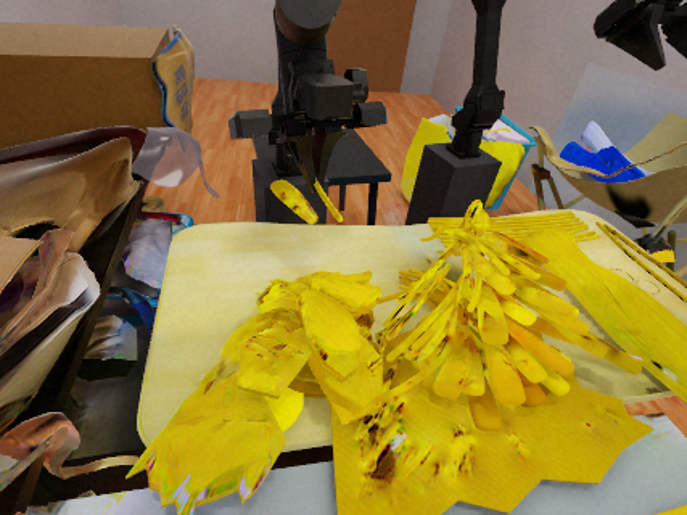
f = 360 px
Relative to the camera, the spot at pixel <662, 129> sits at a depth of 114.5 cm.
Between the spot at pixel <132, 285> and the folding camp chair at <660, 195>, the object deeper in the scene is the folding camp chair at <660, 195>.
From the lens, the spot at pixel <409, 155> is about 167.0 cm away.
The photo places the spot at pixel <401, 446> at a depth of 34.6 cm.
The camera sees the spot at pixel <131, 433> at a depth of 49.2 cm.
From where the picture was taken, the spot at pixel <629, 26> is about 50.5 cm away.
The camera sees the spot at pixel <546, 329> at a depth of 41.2 cm.
